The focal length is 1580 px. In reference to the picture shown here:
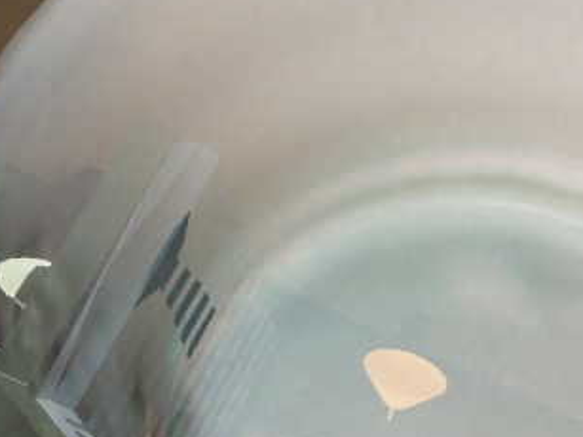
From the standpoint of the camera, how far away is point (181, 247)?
12.9cm

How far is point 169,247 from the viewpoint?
4.99 inches

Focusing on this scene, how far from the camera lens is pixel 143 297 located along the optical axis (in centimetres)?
12.6

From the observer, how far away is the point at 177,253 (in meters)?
0.129
